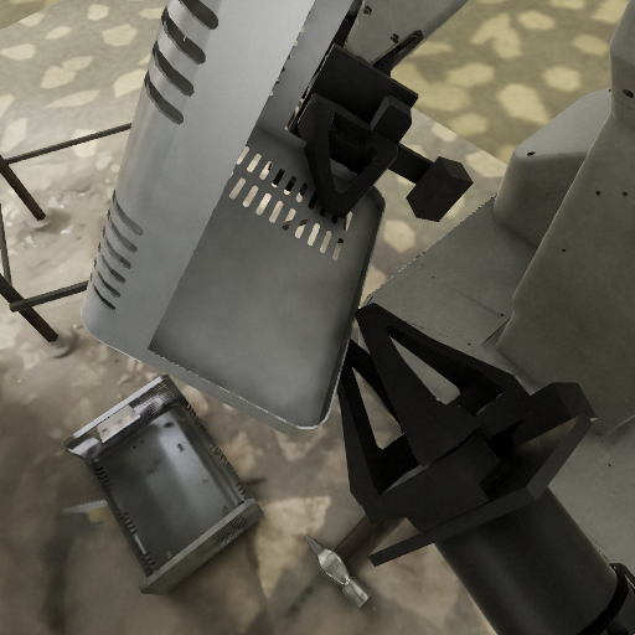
Operator: What is the depth value of the hammer seen at (360,532)? In cm, please.
Robot: Roughly 78.6 centimeters.
Operator: How far into the scene is the grey metal chassis seen at (186,272), counting from the camera? In cm, please.
Robot: About 23.7 centimeters.
Operator: Looking at this photo, what's the depth of the spot at (335,39)? In cm, please.
Robot: 42.3 centimeters, roughly.
Operator: Estimate how far from the lens the spot at (578,583) is. In cm, please.
Robot: 20.5 centimeters from the camera.
Operator: What's the front-to-back distance from the spot at (417,340) to the spot at (538,427), relative to the camera? In cm, please.
Robot: The spot at (538,427) is farther by 4.5 centimeters.
